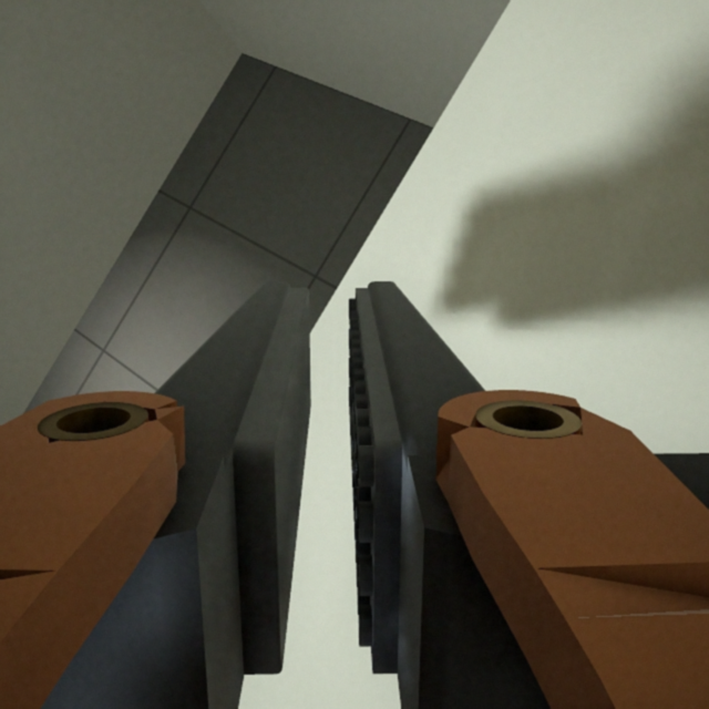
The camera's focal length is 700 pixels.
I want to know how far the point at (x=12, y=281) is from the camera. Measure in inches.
I'd estimate 59.9 inches.
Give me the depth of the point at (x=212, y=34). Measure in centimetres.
Close to 163.3 centimetres.
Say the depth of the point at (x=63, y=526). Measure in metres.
Roughly 0.029 metres.
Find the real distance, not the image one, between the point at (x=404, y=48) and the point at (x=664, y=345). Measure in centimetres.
Around 121.0 centimetres.
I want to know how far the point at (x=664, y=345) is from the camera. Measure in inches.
The camera is 5.2 inches from the point at (x=664, y=345).
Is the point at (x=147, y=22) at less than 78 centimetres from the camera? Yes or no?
no
